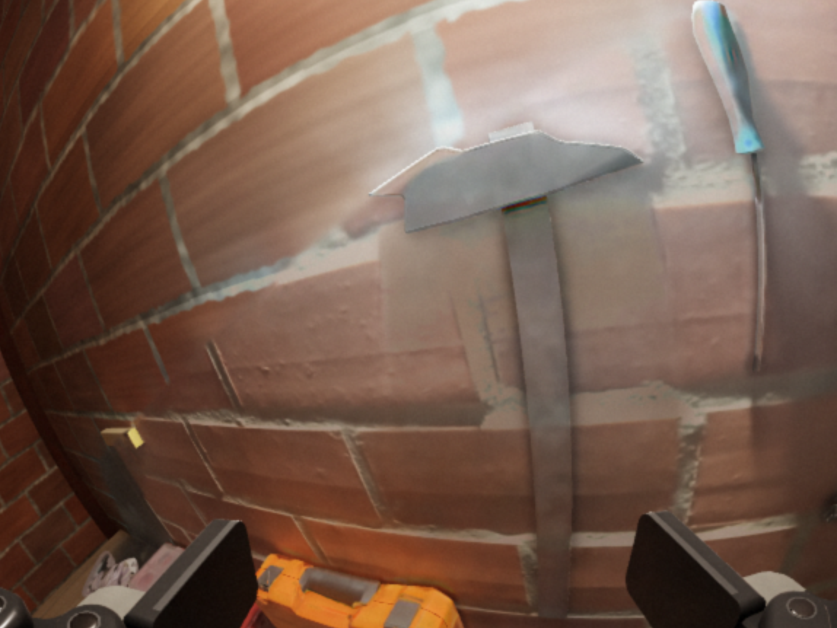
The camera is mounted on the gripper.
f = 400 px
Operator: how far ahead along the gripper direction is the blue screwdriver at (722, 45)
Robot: 62 millimeters.
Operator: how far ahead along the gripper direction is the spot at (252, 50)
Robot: 189 millimeters.
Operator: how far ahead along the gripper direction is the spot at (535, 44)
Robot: 127 millimeters.
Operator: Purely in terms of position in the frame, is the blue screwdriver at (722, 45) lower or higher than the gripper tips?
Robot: Higher.
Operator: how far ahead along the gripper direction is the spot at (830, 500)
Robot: 130 millimeters.
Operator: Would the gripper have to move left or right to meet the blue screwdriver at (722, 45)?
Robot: Right.
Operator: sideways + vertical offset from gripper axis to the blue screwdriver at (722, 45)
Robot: 156 millimeters right / 206 millimeters up.
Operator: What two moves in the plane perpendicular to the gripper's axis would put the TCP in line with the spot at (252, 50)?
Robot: 150 millimeters left / 281 millimeters up.
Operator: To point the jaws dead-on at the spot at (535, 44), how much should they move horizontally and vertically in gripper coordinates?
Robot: 64 millimeters right / 225 millimeters up.
